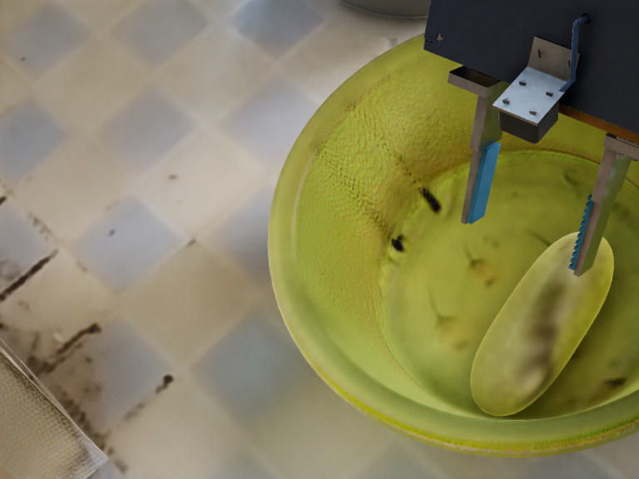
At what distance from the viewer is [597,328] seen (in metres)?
0.84

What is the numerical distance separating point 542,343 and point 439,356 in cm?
8.7

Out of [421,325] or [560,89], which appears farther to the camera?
[421,325]

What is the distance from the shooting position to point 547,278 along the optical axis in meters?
0.81

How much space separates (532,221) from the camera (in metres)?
0.89

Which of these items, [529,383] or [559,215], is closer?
[529,383]

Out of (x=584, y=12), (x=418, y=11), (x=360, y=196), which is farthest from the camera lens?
(x=418, y=11)

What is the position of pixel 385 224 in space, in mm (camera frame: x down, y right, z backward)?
(-11, 46, -886)

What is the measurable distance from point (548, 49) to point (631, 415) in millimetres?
204

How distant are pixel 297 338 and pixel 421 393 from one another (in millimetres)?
94

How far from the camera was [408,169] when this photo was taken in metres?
0.89

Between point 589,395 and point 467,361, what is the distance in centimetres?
8.4

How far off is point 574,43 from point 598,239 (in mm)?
123

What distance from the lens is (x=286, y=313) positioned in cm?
76.7

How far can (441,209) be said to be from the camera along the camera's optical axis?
0.91 m

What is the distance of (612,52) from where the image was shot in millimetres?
636

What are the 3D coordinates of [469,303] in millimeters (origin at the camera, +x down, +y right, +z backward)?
(44, 103, -870)

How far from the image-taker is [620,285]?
33.59 inches

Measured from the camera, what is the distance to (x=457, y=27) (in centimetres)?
68.7

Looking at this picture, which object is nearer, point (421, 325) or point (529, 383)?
point (529, 383)

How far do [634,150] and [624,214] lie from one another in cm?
23.5

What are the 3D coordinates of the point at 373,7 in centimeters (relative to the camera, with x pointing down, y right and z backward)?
(-18.6, 4.3, -101.2)

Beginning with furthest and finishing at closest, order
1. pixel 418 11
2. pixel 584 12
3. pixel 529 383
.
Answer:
1. pixel 418 11
2. pixel 529 383
3. pixel 584 12
